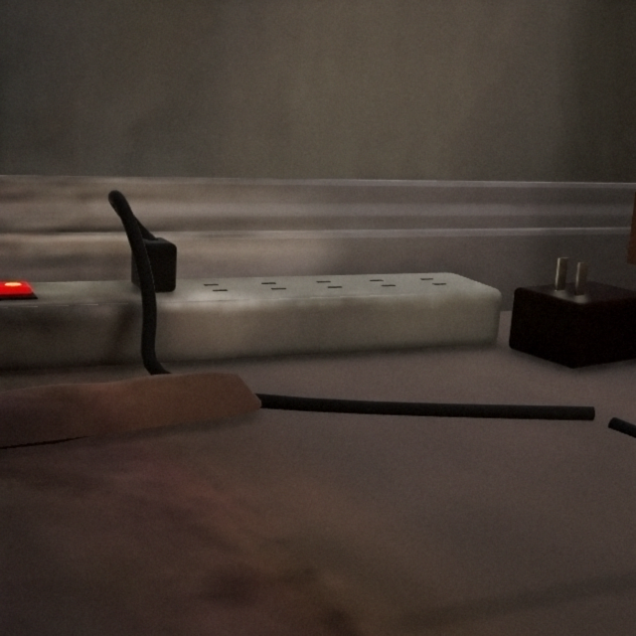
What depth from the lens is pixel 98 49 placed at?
1.660ft

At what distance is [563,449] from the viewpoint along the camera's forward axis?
0.393m

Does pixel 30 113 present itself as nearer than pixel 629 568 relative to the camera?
No

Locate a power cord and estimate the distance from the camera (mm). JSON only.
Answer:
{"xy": [601, 328], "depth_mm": 506}

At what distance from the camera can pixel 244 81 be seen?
540mm

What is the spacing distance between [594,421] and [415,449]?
8.7 cm

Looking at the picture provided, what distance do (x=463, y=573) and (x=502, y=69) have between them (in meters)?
0.382

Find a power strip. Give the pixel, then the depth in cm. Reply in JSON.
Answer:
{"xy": [314, 317], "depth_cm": 49.6}

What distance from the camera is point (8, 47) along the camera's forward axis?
19.24 inches

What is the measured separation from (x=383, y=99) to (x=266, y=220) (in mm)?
92

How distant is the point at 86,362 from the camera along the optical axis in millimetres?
457

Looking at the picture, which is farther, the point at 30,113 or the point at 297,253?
the point at 297,253

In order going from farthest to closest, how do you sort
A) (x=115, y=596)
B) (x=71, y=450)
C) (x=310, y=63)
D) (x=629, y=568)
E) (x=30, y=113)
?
(x=310, y=63), (x=30, y=113), (x=71, y=450), (x=629, y=568), (x=115, y=596)

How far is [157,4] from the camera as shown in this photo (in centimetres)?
51.3

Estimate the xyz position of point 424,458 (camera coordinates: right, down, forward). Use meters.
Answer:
(0.037, 0.049, 0.375)

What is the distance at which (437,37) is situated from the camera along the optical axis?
1.908 feet

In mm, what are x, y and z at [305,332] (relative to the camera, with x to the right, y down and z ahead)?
(-6, 7, 496)

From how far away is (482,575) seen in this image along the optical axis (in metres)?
0.289

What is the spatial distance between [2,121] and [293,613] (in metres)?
0.315
